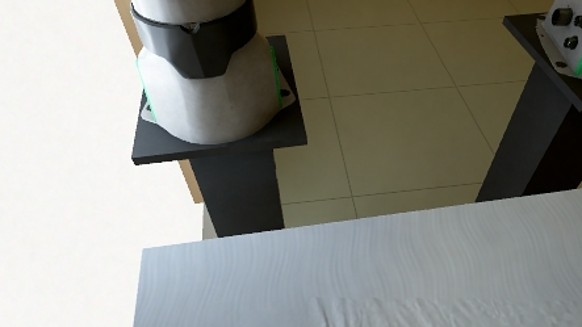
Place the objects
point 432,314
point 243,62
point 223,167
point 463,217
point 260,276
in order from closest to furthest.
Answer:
1. point 432,314
2. point 260,276
3. point 463,217
4. point 243,62
5. point 223,167

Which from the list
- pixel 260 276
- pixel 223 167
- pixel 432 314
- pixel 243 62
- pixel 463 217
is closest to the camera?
pixel 432 314

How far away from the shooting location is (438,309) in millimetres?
335

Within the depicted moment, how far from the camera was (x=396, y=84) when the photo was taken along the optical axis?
6.439ft

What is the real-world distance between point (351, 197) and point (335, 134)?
0.349 m

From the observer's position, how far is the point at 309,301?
0.351m

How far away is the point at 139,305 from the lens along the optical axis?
14.27 inches

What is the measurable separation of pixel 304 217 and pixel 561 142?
93.3 centimetres

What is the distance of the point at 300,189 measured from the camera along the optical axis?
1.537m

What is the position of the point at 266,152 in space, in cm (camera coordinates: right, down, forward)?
(-3.2, -1.2, 57.3)

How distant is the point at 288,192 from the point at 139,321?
3.894 feet

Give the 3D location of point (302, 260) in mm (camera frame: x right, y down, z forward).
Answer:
(12, 92, 381)

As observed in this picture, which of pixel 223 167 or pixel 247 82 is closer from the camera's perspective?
pixel 247 82

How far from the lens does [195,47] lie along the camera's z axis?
41.2 centimetres

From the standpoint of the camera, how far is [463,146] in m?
1.641

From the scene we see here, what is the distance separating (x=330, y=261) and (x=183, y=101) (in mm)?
229

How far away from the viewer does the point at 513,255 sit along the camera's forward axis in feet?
1.201

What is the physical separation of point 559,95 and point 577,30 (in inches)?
3.72

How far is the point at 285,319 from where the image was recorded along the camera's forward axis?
0.341 meters

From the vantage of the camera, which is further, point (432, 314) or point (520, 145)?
point (520, 145)

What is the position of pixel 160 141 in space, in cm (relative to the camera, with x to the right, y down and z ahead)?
(-14.5, -2.3, 49.2)

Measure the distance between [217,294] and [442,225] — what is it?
224 millimetres

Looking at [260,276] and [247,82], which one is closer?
[260,276]
